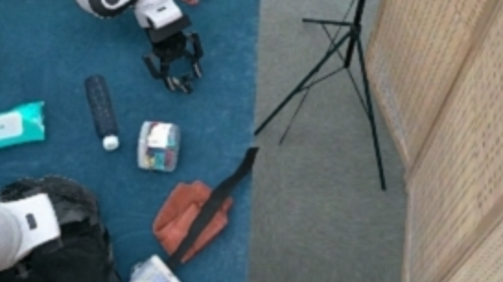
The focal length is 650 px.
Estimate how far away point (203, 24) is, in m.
1.62
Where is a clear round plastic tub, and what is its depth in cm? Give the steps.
Location: (159, 155)
Opposite edges: (158, 169), (164, 123)
Size in the image = √((164 - 158)² + (169 - 123)²) = 46 px
Real size ≈ 9.6 cm
Depth = focal length · real size / size in the image = 650 · 9.6 / 46 = 135.7 cm
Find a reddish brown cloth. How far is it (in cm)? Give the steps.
Location: (187, 196)
Opposite edges: (160, 241), (200, 181)
Size in the image = √((200 - 160)² + (241 - 181)²) = 72 px
Real size ≈ 15.5 cm
Depth = focal length · real size / size in the image = 650 · 15.5 / 72 = 139.9 cm
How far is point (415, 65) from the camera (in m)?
1.87
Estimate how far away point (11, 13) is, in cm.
169.1
